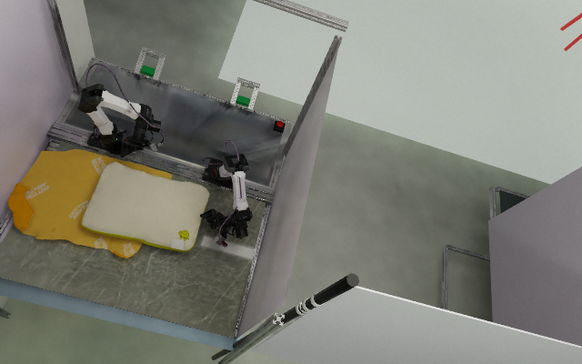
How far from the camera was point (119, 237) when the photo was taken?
81.46 inches

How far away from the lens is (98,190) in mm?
2074

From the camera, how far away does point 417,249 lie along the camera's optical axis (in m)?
3.33

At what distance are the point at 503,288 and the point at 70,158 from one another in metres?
2.42

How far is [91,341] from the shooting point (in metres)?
2.52

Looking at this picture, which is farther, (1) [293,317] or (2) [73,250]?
(2) [73,250]

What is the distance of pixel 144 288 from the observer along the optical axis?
78.61 inches

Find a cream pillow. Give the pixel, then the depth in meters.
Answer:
[120, 215], 2.027 meters

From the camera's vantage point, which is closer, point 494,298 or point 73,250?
point 73,250

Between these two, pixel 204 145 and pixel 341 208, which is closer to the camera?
pixel 204 145

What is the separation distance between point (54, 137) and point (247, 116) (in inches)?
40.71

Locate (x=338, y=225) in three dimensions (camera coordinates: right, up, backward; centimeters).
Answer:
(35.9, -32.5, -325.9)

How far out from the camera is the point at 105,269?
199.2 cm

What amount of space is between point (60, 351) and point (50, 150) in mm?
1154

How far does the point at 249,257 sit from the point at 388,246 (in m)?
1.45

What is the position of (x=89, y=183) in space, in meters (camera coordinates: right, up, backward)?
(-0.999, -0.007, -2.150)

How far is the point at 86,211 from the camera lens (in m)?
2.02

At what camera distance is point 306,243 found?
3127 mm
